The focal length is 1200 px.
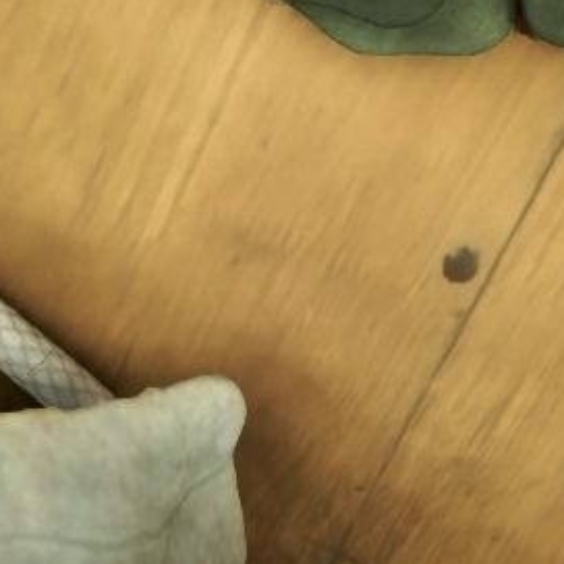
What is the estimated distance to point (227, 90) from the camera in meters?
0.29

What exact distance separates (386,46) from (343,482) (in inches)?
4.27

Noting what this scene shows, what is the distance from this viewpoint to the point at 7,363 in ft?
0.93

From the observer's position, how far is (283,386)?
305 millimetres

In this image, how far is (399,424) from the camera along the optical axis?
310mm

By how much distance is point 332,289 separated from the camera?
0.991 feet

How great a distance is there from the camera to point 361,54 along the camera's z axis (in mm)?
294

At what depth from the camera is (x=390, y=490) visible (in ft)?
1.02

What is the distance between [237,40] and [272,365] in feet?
0.26

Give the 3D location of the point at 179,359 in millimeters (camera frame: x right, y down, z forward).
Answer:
(-26, 20, 301)

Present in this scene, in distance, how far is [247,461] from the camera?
307 millimetres

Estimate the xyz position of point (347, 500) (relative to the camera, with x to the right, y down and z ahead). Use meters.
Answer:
(0.017, 0.056, 0.311)

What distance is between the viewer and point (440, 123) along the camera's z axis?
29.8cm

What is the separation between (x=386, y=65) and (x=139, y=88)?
0.06 m

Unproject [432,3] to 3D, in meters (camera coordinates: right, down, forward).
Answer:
(0.030, -0.056, 0.254)
